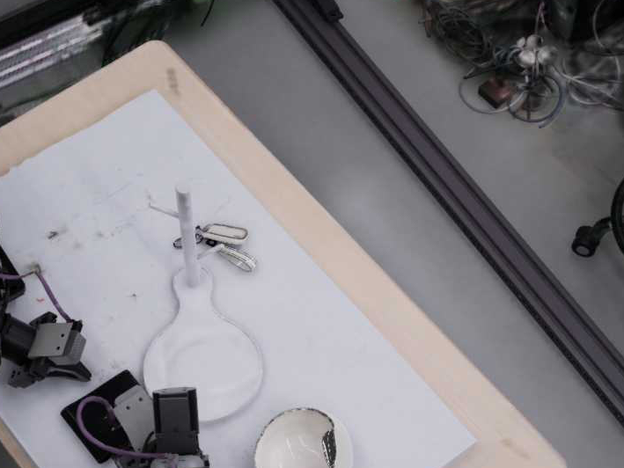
| camera range to point column 128, row 43 | 3.3m |
| the white peg stand at pixel column 216, row 373 to point column 319, row 445 dist | 0.2m |
| the cream car key case at pixel column 217, row 232 z distance from camera | 2.4m |
